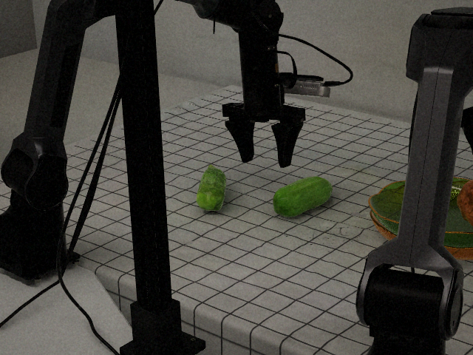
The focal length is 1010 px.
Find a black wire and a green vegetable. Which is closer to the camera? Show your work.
Black wire: pixel (71, 208), depth ≈ 113.1 cm
Green vegetable: pixel (208, 188), depth ≈ 157.1 cm
Compare the depths: 113.1 < 157.1
Closer: black wire
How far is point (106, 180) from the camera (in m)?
1.735
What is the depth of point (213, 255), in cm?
144.9
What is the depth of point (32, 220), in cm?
136.7
